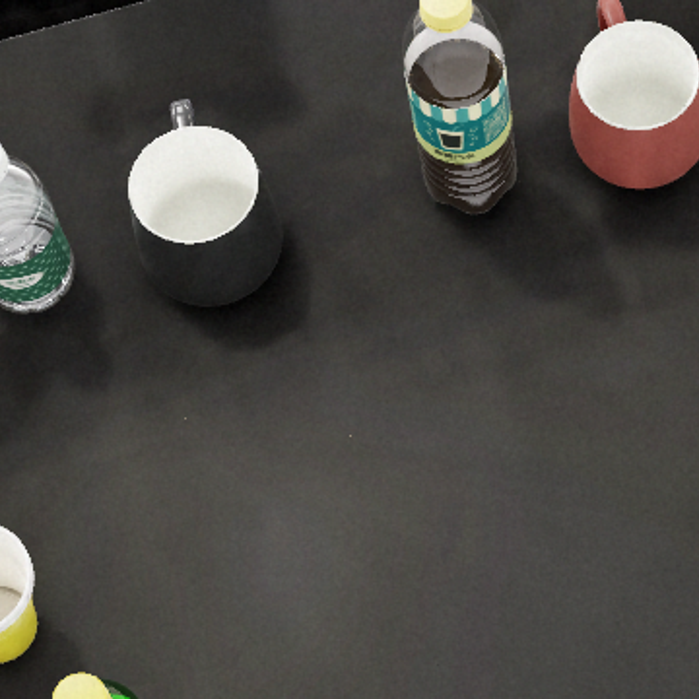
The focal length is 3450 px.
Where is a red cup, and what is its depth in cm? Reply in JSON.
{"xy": [643, 111], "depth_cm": 226.9}
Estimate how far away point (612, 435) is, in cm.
218.4
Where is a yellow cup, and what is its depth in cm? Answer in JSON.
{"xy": [24, 622], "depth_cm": 210.4}
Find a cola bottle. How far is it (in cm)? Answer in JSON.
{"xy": [478, 142], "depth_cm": 214.9}
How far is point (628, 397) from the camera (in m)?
2.194
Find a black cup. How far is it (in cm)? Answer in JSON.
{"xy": [202, 237], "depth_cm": 224.4}
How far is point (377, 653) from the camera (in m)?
2.132
